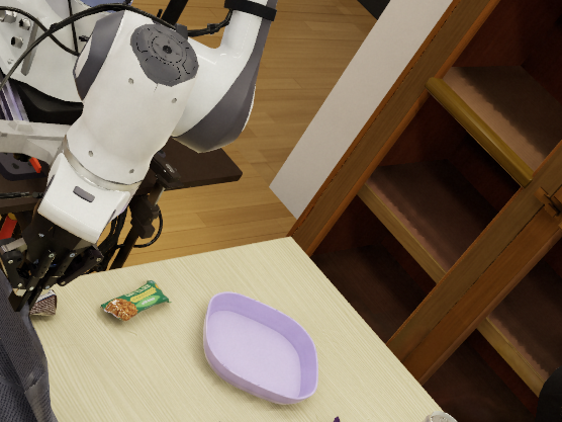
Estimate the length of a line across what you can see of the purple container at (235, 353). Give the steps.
Real size ≈ 18.7 cm
Edges: (204, 325), (318, 375)
Size in the image = √((318 − 204)² + (375 − 325)²) = 124 px
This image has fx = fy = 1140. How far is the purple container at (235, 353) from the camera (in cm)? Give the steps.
Depth = focal length × real size / size in the image = 1140 × 18.7 / 124 = 171.9 cm
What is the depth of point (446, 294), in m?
2.52
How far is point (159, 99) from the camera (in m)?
1.03
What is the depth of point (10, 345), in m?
1.33
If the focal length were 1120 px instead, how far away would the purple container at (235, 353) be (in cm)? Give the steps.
Depth = focal length × real size / size in the image = 1120 × 18.7 / 124 = 168.9 cm
